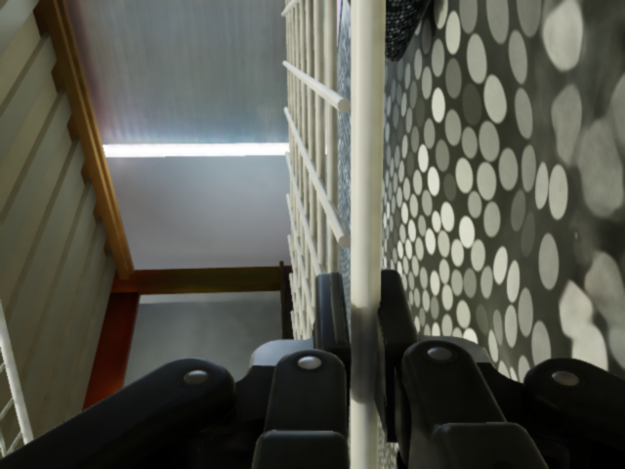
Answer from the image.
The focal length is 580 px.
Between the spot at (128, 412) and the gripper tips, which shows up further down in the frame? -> the spot at (128, 412)
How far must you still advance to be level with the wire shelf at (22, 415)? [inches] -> 7.9 inches
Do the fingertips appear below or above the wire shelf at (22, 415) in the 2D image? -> above
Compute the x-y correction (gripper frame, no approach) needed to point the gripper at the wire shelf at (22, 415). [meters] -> 0.207 meters left, then 0.185 meters down
